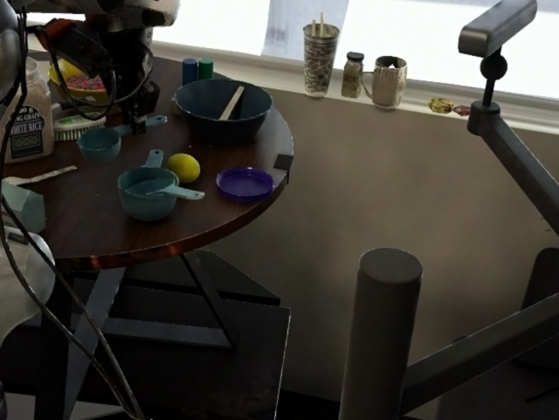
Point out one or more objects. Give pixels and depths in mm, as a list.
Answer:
- paper cup [323, 65]: 2261 mm
- dark blue large bowl [207, 126]: 1587 mm
- small jar [348, 84]: 2303 mm
- purple jar lid [250, 179]: 1532 mm
- small teal measuring cup [99, 151]: 1333 mm
- textured mug [384, 98]: 2259 mm

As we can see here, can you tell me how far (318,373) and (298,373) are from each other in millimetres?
62

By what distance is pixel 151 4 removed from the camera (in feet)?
4.079

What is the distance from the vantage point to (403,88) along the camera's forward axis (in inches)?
89.04

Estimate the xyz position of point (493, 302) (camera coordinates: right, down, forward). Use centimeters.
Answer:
(57.9, 24.9, 251.6)

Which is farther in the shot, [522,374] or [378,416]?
[522,374]

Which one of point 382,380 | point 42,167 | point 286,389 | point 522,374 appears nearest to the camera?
point 382,380

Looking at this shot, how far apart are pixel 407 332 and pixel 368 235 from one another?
1.863 metres

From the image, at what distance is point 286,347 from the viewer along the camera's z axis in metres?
2.760

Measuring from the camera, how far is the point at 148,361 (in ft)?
5.843

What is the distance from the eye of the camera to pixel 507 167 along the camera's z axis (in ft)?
3.356

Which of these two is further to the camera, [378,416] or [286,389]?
[286,389]

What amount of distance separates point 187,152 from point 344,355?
1288mm

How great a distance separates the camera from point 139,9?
123.8 cm

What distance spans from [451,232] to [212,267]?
2.324 feet

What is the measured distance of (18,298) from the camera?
1.000m

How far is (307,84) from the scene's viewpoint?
2.304m

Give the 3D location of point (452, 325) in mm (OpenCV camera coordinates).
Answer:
(479, 321, 2586)
